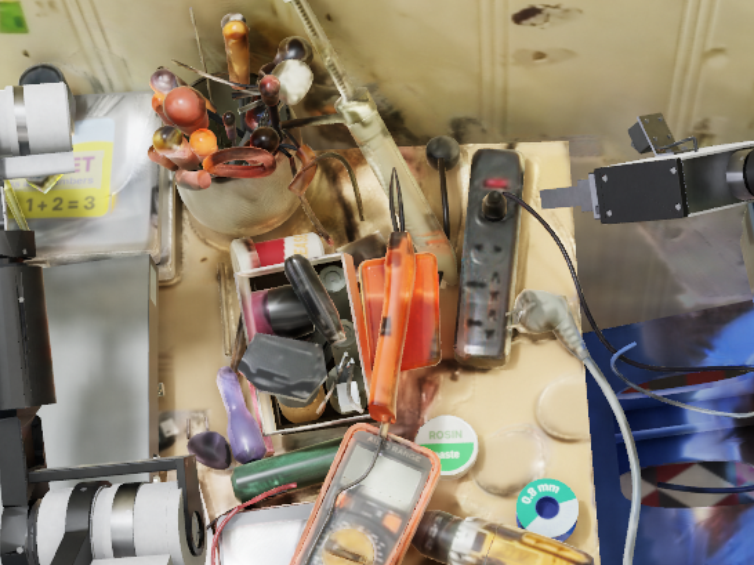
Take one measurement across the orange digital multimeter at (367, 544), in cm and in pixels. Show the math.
True size ~ 7.3 cm
Edge pixels: (325, 525), (402, 560)
Size in the image = sqrt((402 - 325)**2 + (560 - 525)**2) = 85 px
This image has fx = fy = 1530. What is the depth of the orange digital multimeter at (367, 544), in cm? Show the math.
Distance = focal length * true size / size in the image = 1530 * 7.3 / 85 = 131.4 cm
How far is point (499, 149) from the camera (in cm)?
155.0
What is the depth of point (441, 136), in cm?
156.1
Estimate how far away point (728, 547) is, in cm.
167.7
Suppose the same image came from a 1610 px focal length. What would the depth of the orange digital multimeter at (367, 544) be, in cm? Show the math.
Distance = focal length * true size / size in the image = 1610 * 7.3 / 85 = 138.3 cm
